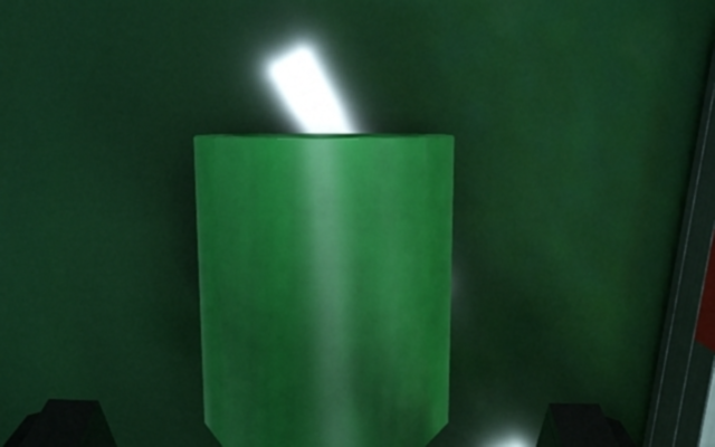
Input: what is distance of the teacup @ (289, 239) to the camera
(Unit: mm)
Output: 100
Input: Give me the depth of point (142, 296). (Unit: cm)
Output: 15.0
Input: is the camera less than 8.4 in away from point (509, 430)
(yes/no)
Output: yes
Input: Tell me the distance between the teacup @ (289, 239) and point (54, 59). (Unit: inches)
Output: 3.1
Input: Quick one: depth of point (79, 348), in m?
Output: 0.152
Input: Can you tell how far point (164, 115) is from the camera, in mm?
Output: 144
